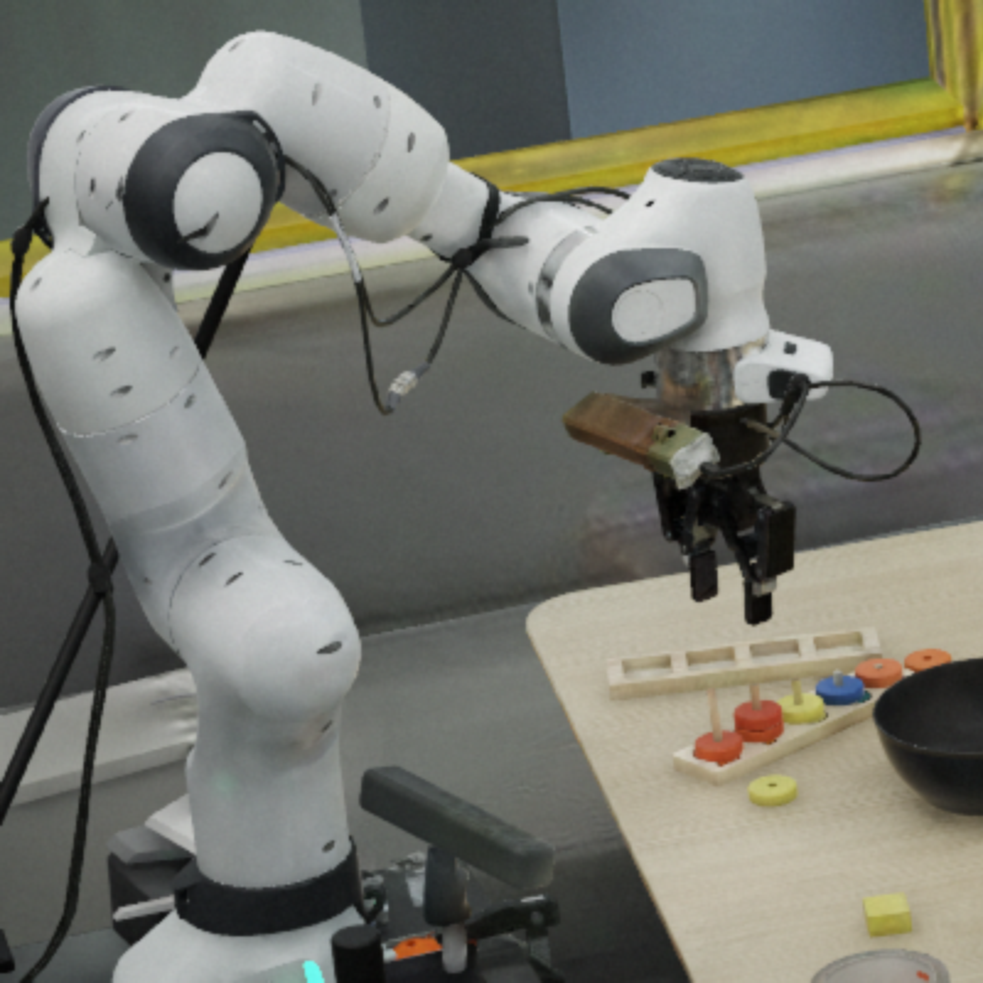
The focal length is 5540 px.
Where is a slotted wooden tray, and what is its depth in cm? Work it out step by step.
Pixel: (846, 654)
Opposite edges: (609, 679), (879, 646)
Apparent span = sqrt((879 - 609)^2 + (679 - 646)^2) = 272 px
Real span: about 21.3 cm
Depth = focal length * real span / apparent span = 5540 * 21.3 / 272 = 433.8 cm
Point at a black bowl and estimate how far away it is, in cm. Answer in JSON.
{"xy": [964, 716], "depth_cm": 417.5}
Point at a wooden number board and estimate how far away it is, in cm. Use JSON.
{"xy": [731, 770], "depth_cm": 416.3}
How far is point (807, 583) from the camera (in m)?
4.504
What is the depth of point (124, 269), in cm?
375.6
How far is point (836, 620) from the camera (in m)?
4.429
